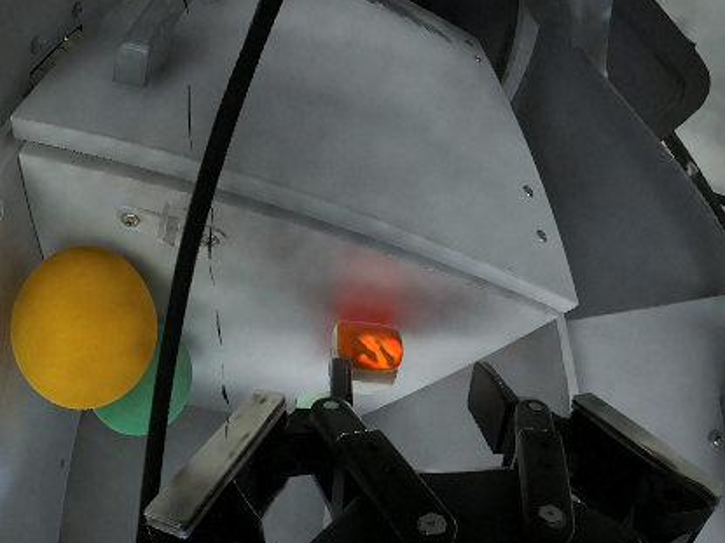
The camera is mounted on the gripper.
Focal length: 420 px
[request] For the surface at (352, 334), give the up-or-down offset from the gripper's boresight in the wrist image.
[reply] 0.6 inches up in the wrist view.
[request] Left/right offset of the surface at (547, 54) with respect to the end effector?
[reply] Close to 4.5 inches right.
[request] Which way is the surface at (413, 393) from the gripper, left or right?
[reply] Right!
